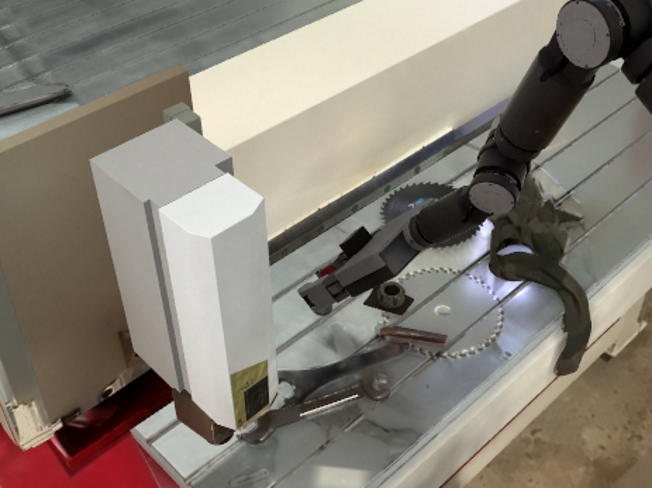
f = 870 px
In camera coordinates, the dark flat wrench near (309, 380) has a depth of 4.3 feet.
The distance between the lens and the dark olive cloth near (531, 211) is 5.0 feet.
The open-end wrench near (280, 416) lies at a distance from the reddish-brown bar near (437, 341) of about 0.9 feet.
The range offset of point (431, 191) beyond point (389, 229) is 1.4 feet.
